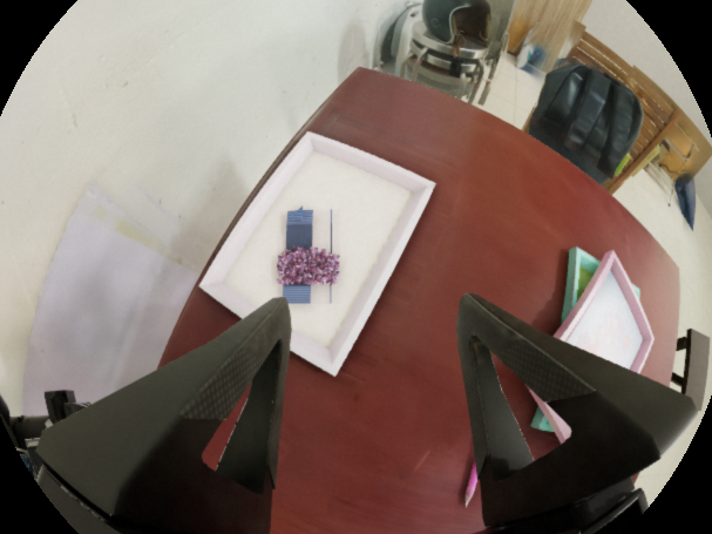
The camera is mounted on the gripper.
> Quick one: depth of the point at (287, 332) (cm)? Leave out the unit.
8.5
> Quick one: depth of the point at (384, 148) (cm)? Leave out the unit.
24.9
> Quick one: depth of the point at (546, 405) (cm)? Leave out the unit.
15.5
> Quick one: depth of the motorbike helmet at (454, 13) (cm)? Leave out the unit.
50.3
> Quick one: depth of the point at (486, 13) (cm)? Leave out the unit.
49.2
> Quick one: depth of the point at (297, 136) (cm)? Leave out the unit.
25.5
